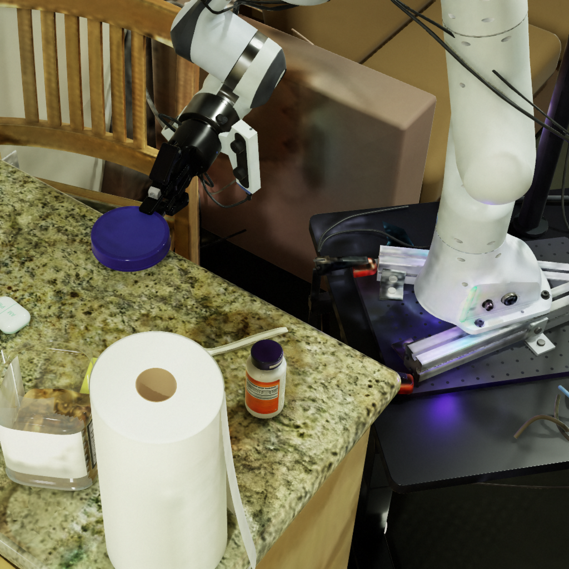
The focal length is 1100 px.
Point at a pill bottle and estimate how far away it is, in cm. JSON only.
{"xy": [270, 398], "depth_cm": 137.2}
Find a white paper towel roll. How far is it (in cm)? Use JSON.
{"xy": [143, 448], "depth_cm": 103.8}
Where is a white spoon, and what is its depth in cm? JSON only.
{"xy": [245, 340], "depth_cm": 149.3}
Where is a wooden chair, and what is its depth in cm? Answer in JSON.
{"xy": [100, 144], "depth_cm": 218.2}
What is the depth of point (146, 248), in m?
1.565
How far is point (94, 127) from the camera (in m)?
2.172
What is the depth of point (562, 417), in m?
1.717
